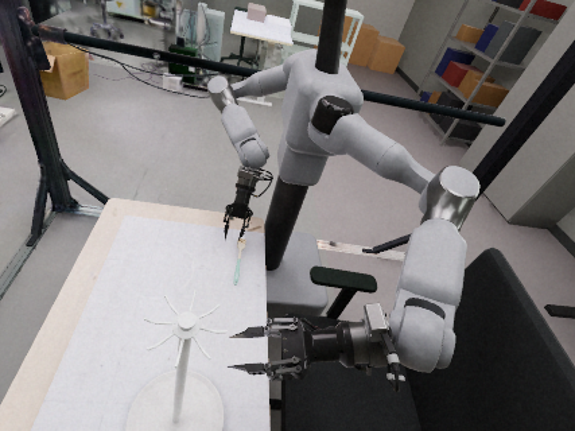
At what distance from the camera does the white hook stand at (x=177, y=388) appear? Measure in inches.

The camera is separated from the white hook stand at (x=177, y=388) by 22 in.

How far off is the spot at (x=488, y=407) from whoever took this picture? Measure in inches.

Along the camera's viewing axis, the spot at (x=488, y=407) is 33 in out.

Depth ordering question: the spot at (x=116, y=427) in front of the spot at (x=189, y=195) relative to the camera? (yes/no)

yes

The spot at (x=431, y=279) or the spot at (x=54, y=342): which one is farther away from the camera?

Between the spot at (x=431, y=279) and the spot at (x=54, y=342), the object deeper in the scene is the spot at (x=54, y=342).

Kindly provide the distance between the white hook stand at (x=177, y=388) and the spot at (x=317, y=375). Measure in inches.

The vector from the white hook stand at (x=177, y=388) to the spot at (x=317, y=375) has a length of 25 in.

